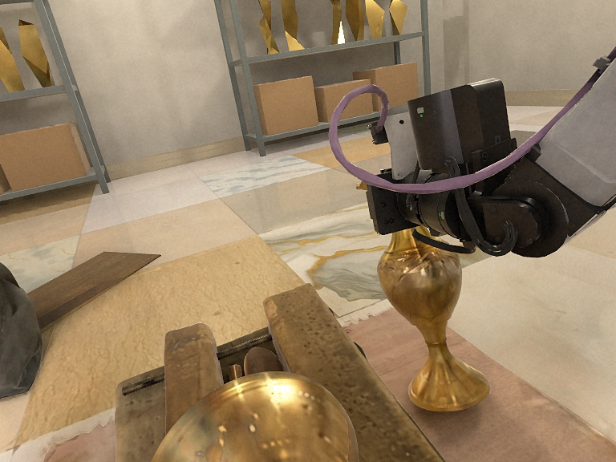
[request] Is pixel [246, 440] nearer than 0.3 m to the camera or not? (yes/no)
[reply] yes
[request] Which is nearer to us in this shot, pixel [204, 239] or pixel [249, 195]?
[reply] pixel [204, 239]
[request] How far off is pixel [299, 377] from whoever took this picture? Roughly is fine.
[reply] ~0.19 m
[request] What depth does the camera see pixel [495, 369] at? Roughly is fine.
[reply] ~0.65 m
